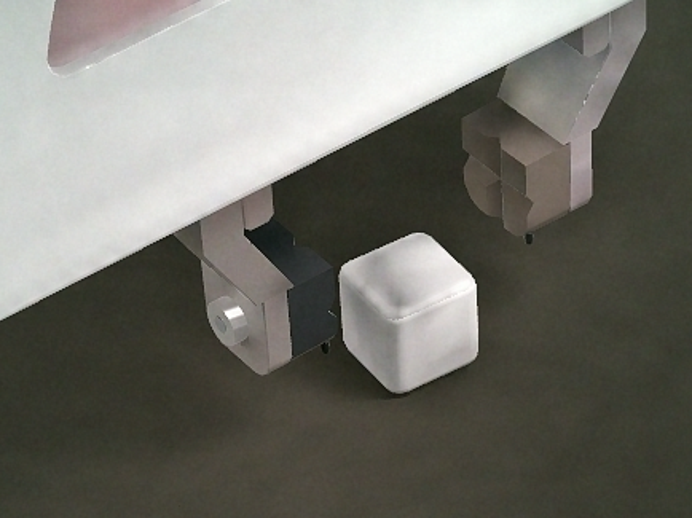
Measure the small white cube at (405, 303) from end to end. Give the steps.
Real span ≈ 2.4 cm
Endpoints: (381, 247), (438, 377)
Apparent span = sqrt((438 - 381)^2 + (377 - 247)^2) = 142 px
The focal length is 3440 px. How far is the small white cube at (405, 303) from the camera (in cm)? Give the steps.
Depth = focal length * real span / apparent span = 3440 * 2.4 / 142 = 58.1 cm
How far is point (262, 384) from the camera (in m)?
0.595
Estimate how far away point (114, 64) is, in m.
0.497
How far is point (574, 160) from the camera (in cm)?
58.7
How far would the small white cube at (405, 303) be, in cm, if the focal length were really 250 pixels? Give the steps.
Depth = focal length * real span / apparent span = 250 * 2.4 / 142 = 4.2 cm
